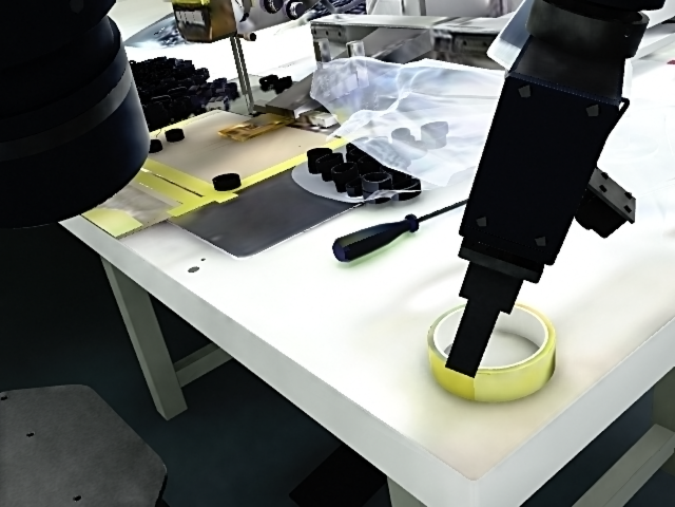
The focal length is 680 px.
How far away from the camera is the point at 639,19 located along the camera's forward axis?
11.99 inches

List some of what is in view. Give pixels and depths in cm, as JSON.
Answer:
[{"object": "black screwdriver", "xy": [348, 243], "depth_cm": 62.9}, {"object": "dark grey mat", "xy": [266, 212], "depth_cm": 77.9}, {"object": "black ring", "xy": [222, 182], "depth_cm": 85.4}]

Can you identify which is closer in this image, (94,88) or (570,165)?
(94,88)

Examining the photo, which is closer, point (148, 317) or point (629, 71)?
point (629, 71)

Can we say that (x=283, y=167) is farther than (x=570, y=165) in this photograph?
Yes

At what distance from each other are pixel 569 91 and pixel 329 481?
1245 millimetres

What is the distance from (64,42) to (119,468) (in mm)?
897

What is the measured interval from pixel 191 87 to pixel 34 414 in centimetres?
65.5

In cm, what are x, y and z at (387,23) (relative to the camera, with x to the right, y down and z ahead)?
(9.1, -41.7, 122.9)

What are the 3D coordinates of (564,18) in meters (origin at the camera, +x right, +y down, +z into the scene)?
(0.097, -0.100, 0.289)

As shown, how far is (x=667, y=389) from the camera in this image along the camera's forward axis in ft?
3.977

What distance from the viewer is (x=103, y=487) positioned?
0.940 metres

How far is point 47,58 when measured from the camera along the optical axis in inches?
7.41

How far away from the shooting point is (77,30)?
18.5 centimetres

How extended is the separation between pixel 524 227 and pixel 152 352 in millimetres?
1426

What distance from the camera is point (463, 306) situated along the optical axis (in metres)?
0.506

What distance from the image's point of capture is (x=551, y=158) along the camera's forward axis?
264 millimetres

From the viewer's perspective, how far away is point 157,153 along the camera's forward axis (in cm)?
105.1
